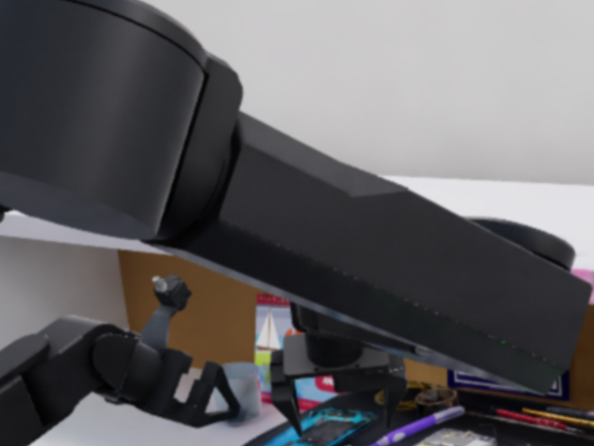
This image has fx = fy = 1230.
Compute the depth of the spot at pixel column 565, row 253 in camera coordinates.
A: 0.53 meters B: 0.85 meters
B
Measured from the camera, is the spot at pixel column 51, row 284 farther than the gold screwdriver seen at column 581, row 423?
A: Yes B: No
A
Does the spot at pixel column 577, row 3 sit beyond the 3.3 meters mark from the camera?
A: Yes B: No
B
